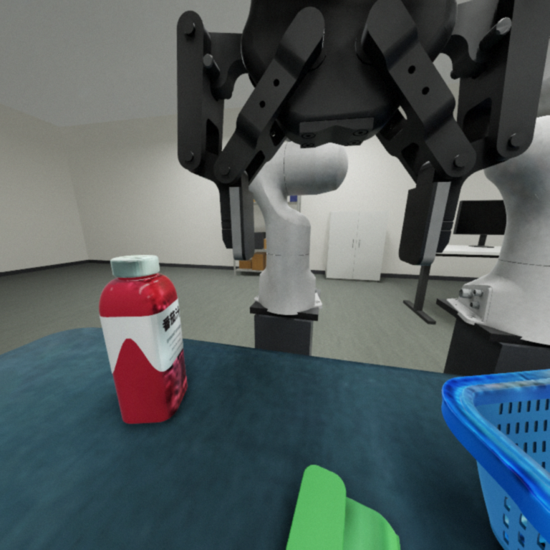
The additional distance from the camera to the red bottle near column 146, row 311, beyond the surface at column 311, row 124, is 4.0 inches.
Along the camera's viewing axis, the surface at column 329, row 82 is 3.2 inches out.
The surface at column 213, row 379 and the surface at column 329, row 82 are 12.8 inches apart.
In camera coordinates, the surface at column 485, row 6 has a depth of 2.9 inches.
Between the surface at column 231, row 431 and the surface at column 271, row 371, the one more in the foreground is the surface at column 231, row 431.
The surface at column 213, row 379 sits 11.2 inches from the camera.
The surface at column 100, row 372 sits 11.7 inches from the camera.
